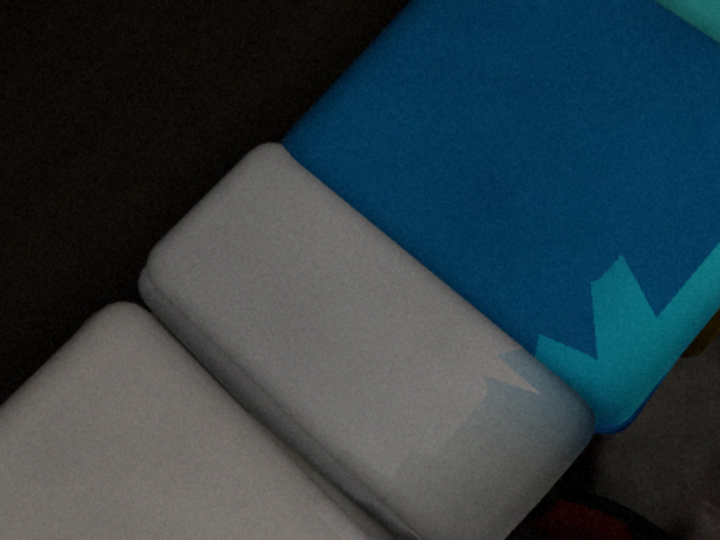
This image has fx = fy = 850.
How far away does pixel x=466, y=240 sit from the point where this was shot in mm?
370 mm
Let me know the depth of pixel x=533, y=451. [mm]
344 mm
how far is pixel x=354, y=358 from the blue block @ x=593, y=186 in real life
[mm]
127 mm
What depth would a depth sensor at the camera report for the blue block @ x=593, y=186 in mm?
372 mm
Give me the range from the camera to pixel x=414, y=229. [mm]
373 mm
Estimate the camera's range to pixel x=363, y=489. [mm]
368 mm
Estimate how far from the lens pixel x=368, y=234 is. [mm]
375 mm
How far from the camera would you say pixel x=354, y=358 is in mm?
359 mm
